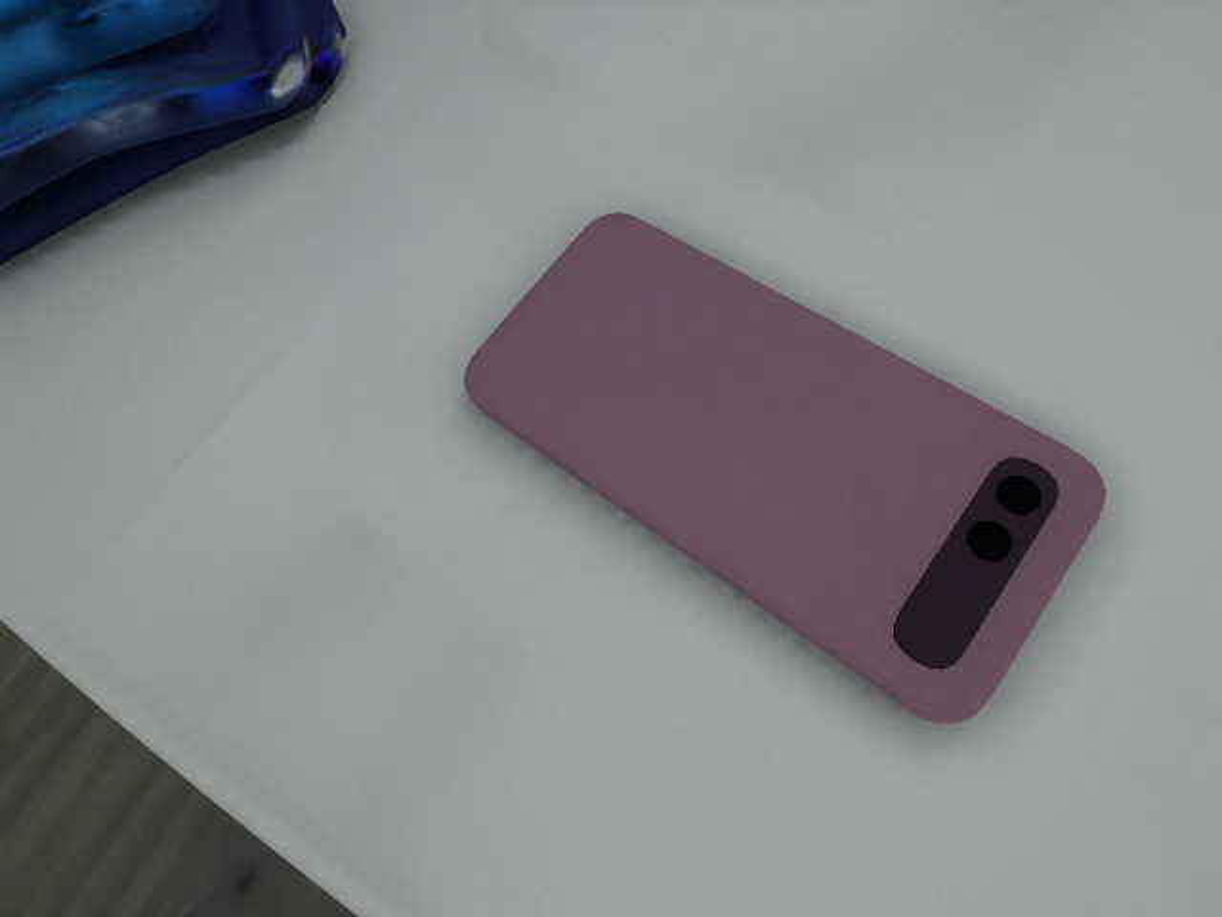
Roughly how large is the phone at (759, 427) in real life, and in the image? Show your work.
Real size ≈ 15.8 cm
Endpoints: (538, 280), (1042, 616)
Size in the image = √((1042 − 538)² + (616 − 280)²) = 606 px
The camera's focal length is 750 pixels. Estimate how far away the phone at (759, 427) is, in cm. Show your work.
Depth = focal length × real size ÷ size in the image = 750 × 15.8 ÷ 606 = 19.6 cm
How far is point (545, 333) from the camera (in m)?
0.217
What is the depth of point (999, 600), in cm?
17.3
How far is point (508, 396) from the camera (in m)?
0.211
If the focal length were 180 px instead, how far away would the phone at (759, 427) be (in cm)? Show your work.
Depth = focal length × real size ÷ size in the image = 180 × 15.8 ÷ 606 = 4.7 cm
